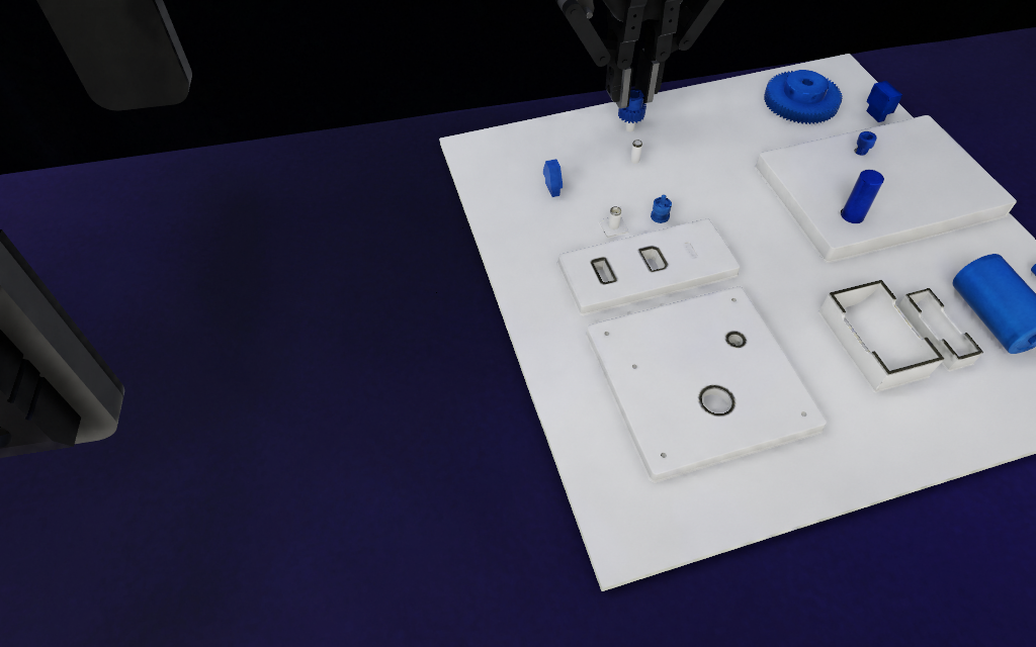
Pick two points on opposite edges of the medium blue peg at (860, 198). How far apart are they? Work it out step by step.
True span ≈ 4.0 cm
Opposite edges: (849, 222), (875, 170)
Span in the image = √((875 - 849)² + (222 - 170)²) = 58 px
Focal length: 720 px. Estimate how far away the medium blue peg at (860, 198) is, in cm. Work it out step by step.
Distance from the camera = focal length · true span / span in the image = 720 · 4.0 / 58 = 49.7 cm
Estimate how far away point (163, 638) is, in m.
0.372
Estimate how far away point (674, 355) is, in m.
0.452
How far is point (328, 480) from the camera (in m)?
0.423
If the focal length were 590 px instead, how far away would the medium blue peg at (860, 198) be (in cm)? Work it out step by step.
Distance from the camera = focal length · true span / span in the image = 590 · 4.0 / 58 = 40.7 cm
